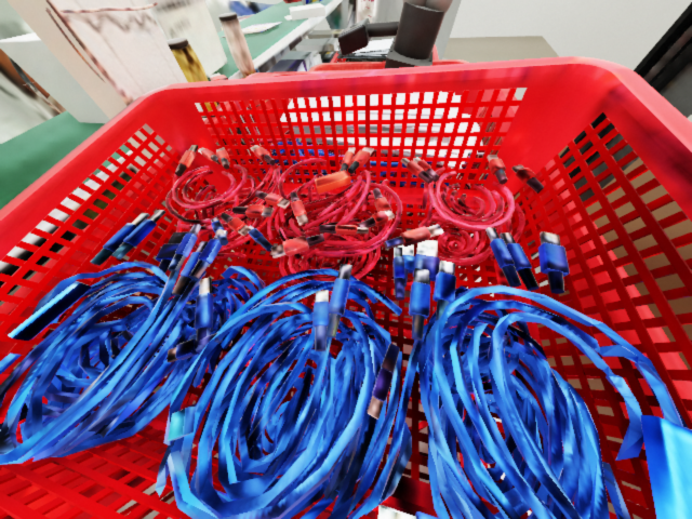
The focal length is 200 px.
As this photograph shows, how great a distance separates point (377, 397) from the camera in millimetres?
69

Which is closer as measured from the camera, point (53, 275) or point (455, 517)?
point (455, 517)

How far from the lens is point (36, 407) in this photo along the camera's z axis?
8.1cm

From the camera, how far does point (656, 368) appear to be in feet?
0.221

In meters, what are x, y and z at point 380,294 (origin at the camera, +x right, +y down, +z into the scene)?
(0.016, 0.016, 0.095)

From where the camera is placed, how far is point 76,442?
0.073 m

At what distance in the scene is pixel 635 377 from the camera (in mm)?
72

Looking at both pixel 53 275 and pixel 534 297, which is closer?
pixel 534 297

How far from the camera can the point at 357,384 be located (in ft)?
0.336

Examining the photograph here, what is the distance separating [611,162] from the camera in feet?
0.293

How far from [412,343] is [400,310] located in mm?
41

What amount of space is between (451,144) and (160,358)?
19.9 centimetres

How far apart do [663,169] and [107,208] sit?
268mm

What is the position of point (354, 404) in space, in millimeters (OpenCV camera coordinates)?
(4, 70, 99)

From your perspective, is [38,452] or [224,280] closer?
[38,452]

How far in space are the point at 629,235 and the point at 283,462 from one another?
0.150 meters

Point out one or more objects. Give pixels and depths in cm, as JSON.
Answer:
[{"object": "red cable basket", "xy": [545, 115], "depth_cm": 11.9}]

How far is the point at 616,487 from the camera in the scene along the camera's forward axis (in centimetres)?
7.0
